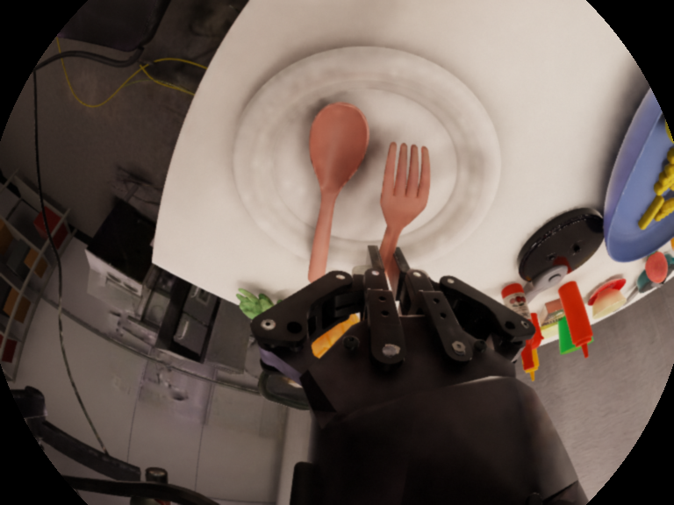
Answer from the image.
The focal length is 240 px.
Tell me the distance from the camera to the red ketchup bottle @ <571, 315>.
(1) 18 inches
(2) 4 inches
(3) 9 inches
(3) 9 inches
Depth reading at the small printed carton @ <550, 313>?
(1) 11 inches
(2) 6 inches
(1) 11 inches
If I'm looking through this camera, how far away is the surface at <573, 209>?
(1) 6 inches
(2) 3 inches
(1) 6 inches
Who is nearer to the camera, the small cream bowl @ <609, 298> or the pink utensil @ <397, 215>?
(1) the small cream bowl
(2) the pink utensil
(2) the pink utensil
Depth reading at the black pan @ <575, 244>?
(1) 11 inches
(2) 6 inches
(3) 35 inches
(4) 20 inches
(2) 6 inches
